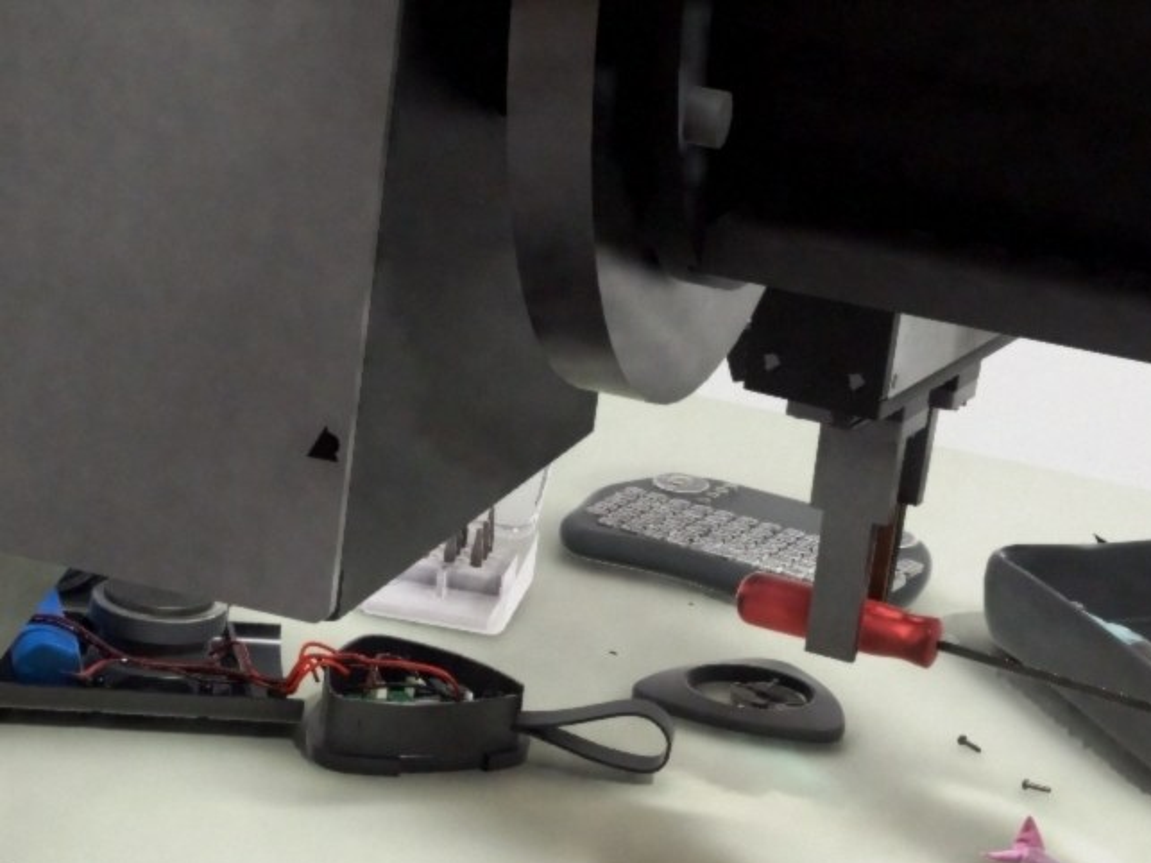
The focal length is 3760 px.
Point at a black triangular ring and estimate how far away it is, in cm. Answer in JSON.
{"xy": [673, 690], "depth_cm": 129.4}
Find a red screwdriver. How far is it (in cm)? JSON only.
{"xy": [903, 634], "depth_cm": 117.8}
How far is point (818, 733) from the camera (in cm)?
127.7
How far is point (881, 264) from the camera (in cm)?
67.5
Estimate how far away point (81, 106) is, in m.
0.664
